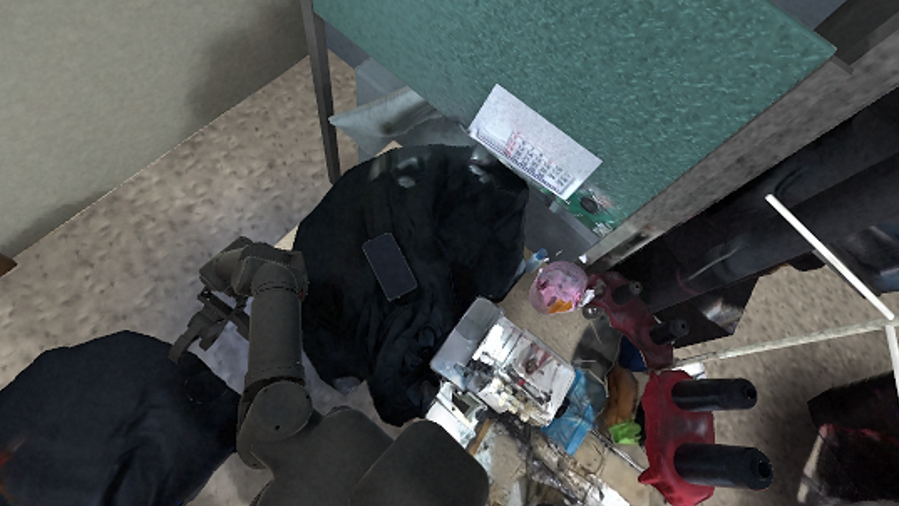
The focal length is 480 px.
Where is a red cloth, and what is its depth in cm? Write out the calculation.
Position in the image: (677, 429)
Edges: (646, 438), (714, 438)
Span in the image = 714 − 646 = 68 px
Actual span ≈ 15.6 cm
Depth = focal length × actual span / span in the image = 480 × 15.6 / 68 = 110.1 cm
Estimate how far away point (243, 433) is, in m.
0.73
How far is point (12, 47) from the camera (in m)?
1.28
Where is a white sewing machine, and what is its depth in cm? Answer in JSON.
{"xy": [488, 366], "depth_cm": 105.1}
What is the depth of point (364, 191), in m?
1.26
